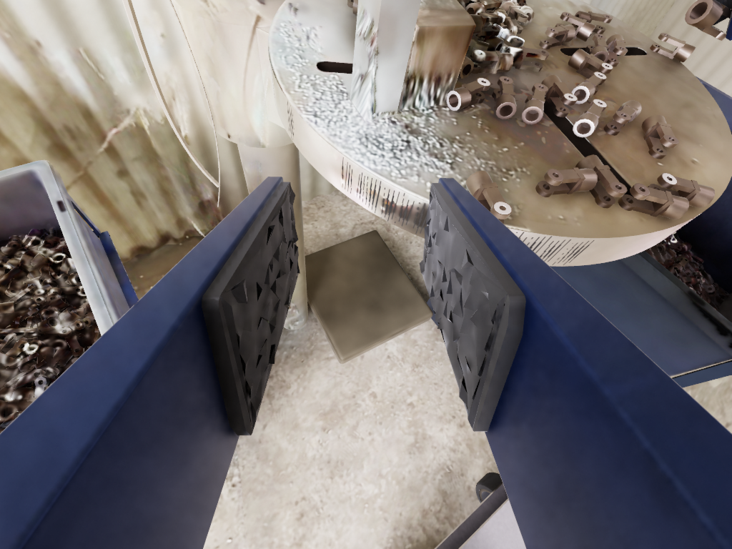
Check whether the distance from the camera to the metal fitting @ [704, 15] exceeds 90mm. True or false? true
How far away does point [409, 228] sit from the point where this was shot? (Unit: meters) It's 0.219m away.
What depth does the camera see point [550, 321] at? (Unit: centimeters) Roughly 3.6cm.
